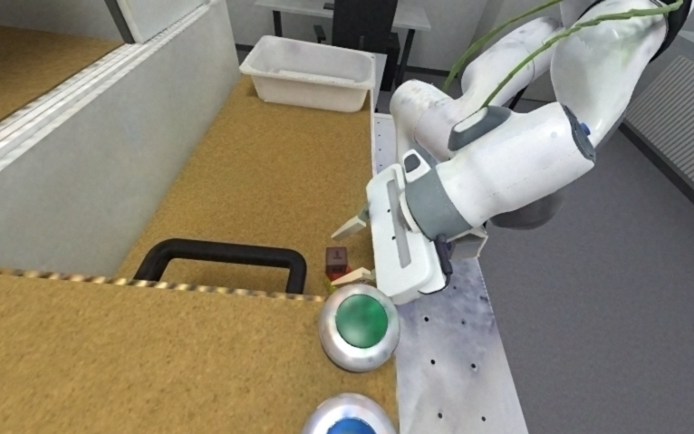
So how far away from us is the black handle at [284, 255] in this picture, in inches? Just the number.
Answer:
14.2
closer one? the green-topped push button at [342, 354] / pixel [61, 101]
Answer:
green-topped push button at [342, 354]
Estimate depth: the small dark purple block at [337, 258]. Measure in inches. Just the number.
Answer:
16.7
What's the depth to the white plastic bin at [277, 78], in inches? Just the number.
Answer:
31.5
